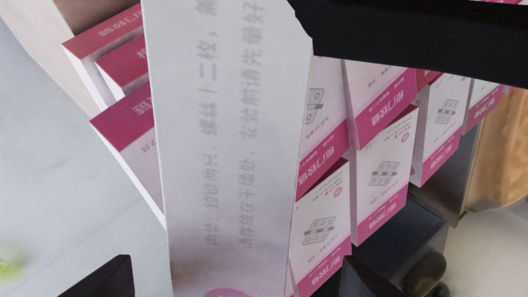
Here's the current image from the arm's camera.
How far left or right of the fingertips is the spot at pixel 420,164? (Unit: mm) Tell me briefly.
Just about 157 millimeters to the right.
How long is a straight line from the fingertips to the spot at pixel 449,130? (Unit: mm) Tell me briefly.
359 millimeters, roughly.
Would the tool's pointing direction hit within 20 millimeters of the spot at pixel 128,107? True or false?
False
